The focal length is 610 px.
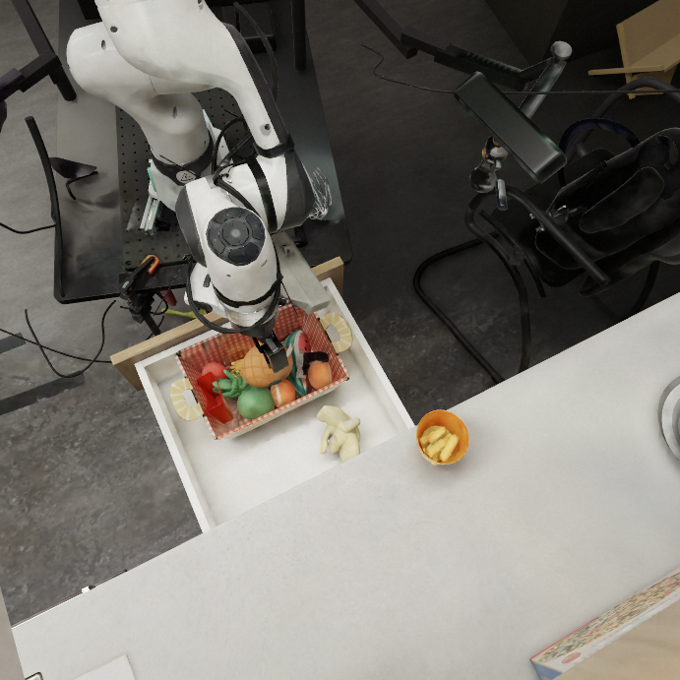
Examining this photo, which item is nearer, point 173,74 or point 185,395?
point 173,74

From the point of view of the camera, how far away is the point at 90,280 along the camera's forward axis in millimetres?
1220

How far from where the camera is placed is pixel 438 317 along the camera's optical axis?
6.590 ft

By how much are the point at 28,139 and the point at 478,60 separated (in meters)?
1.94

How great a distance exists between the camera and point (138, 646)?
0.86 m

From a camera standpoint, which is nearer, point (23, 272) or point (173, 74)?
point (173, 74)

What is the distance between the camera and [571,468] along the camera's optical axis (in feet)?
3.17

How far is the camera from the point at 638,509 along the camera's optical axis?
0.94 meters

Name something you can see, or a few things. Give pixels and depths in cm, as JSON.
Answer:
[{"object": "pale yellow toy", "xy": [348, 446], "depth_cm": 108.6}, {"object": "red container", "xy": [221, 404], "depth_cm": 105.2}]

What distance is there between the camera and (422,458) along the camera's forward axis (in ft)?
3.17

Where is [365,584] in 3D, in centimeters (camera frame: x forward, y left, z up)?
(89.5, -3.7, -35.7)

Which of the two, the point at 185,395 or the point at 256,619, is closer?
the point at 256,619

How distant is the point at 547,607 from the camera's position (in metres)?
0.89

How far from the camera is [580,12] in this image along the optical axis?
87.57 inches

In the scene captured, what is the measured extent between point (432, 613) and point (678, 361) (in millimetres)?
592

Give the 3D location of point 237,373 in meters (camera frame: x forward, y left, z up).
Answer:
(1.119, 0.189, -0.061)

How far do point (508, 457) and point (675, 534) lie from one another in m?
0.27

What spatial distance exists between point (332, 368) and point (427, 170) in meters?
1.36
